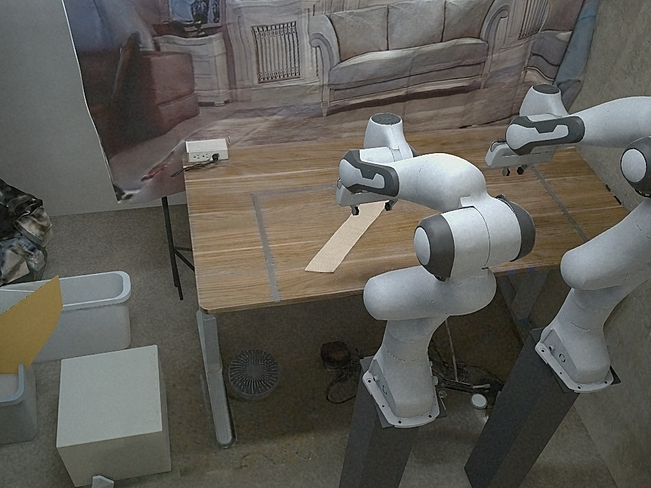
The estimated distance from the beige cloth strip located at (358, 227) to the white power outlet box located at (203, 154) is 0.61 m.
A string stretched from pixel (442, 48) to the floor fan located at (253, 382) would measure 1.46 m.
The floor fan located at (253, 382) is at a depth of 2.57 m.
The z-distance from the camera to the beige cloth strip located at (358, 227) is 2.06 m.
The distance of pixel (463, 34) from pixel (599, 40) is about 0.51 m.
Depth-wise, of pixel (506, 474) and pixel (391, 350), the nearer is pixel (391, 350).
